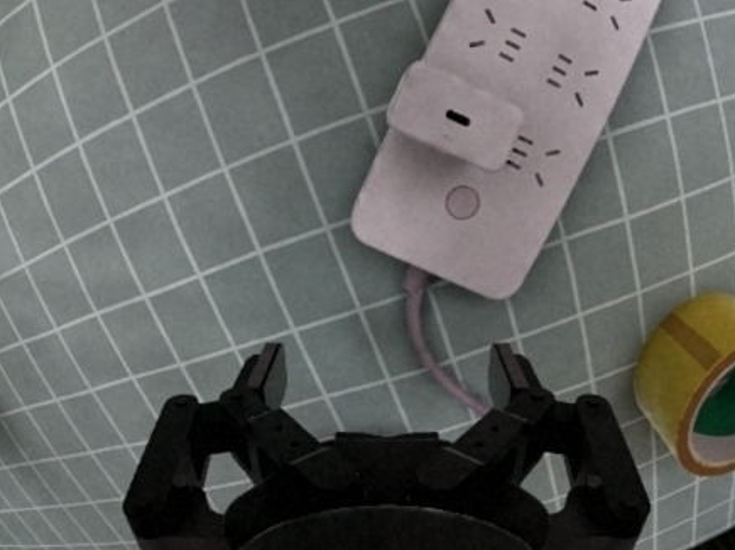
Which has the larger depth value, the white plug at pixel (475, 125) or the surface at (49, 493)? the surface at (49, 493)
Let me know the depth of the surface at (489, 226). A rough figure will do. 0.23 m
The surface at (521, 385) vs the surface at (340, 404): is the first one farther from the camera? no
